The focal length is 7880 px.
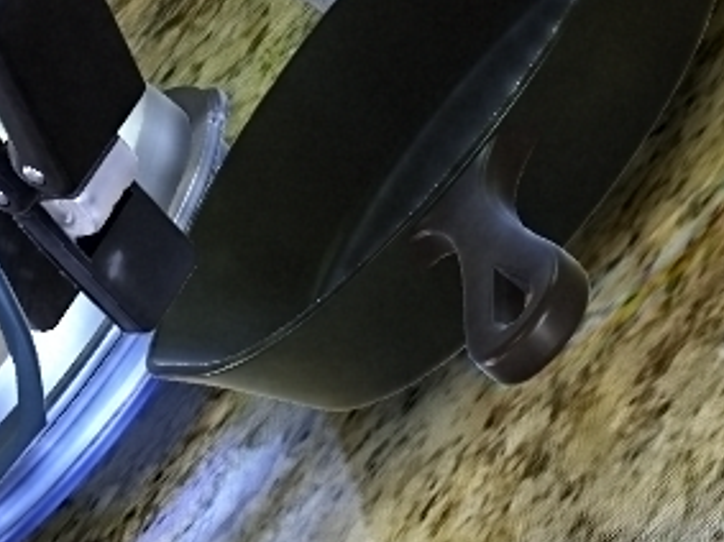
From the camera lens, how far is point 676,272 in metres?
1.516

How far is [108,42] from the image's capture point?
1441mm

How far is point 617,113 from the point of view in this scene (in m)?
1.571

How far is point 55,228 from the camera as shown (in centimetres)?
147.6

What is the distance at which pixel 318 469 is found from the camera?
63.66 inches

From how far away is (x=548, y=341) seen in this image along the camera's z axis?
1461 millimetres

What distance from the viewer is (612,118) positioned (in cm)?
157.0

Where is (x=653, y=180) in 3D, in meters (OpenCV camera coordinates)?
(0.058, -0.018, 1.563)

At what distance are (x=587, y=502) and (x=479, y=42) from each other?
0.242 metres

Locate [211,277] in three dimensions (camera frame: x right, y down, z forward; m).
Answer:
(-0.032, 0.001, 1.672)

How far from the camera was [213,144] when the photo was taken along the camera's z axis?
1.732 meters

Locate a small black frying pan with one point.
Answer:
[500, 126]
